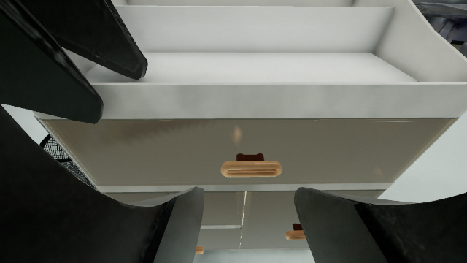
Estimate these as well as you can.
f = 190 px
Say whether the arm needs to shift left or right to align with the surface at (x=107, y=60).
Left.
sideways and vertical correction to aim the gripper at the surface at (x=70, y=17) in cm?
8.8 cm to the left / 9.0 cm up.
Report the distance the surface at (x=70, y=17) lies ahead of the fingertips along the gripper's heading. Report lengths in cm.
Roughly 2.1 cm.
How do I reposition the tool tip sideways and up or down so it's aimed at the surface at (x=311, y=58) in cm?
5.4 cm to the right / 6.4 cm up.
